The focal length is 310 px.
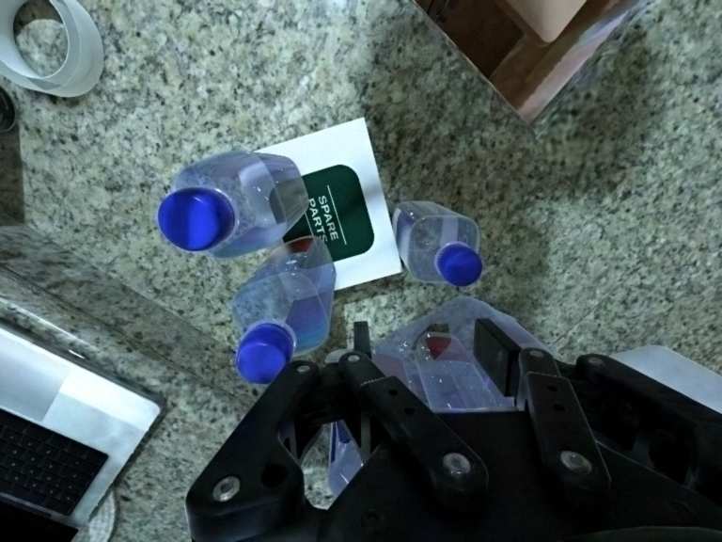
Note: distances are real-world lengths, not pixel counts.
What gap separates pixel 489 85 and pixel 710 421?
37.0 centimetres

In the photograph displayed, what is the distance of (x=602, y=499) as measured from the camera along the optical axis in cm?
6.0

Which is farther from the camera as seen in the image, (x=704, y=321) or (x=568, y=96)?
(x=704, y=321)

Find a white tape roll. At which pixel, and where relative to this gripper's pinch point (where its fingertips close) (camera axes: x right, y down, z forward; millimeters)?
(85, 60), offset (-307, -243, 138)

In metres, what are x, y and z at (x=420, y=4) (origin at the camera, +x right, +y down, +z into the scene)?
(0.198, -0.885, 1.018)

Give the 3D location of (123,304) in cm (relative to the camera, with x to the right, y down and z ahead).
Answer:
(-29.6, 4.2, 38.2)

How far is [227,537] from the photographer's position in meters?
0.061

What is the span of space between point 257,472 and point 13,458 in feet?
1.517

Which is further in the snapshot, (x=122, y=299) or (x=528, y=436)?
(x=122, y=299)

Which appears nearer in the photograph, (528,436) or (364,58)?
(528,436)

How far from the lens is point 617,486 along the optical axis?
0.218 ft

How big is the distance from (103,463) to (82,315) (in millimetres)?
166

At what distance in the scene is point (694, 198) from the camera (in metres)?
0.395

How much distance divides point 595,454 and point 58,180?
525 millimetres

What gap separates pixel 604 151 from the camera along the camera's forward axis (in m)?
0.373

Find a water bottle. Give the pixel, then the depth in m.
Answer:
[426,244], 0.255 m

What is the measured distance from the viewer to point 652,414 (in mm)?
91

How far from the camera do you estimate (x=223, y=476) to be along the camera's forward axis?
68mm

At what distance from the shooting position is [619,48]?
339mm
